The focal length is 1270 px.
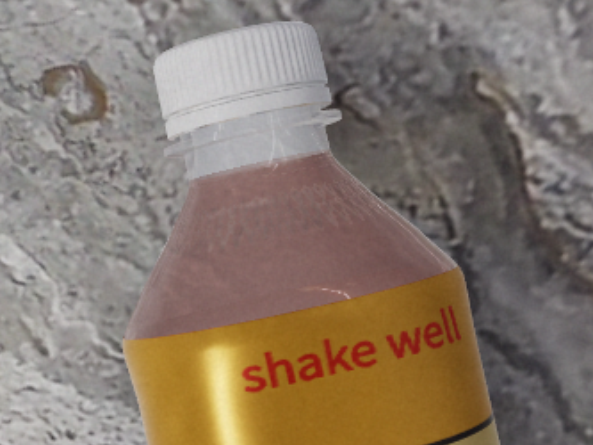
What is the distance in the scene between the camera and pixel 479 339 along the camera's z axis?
0.271 m

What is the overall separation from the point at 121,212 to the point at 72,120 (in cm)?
2.1

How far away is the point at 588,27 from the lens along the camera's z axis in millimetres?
274

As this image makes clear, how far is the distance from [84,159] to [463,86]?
0.265 feet

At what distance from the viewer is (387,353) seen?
20.5 centimetres

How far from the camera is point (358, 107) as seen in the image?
0.268 meters

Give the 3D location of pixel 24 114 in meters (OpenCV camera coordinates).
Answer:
(-0.056, -0.022, 0.261)

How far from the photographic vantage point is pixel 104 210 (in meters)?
0.262

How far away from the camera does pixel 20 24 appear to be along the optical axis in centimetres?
26.1

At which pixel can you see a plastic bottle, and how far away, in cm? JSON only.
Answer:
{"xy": [289, 396], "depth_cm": 20.2}

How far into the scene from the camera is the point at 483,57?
27.2 centimetres

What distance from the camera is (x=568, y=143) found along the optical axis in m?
0.273

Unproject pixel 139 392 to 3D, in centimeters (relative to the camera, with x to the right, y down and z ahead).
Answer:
(-2.7, 3.0, 21.8)
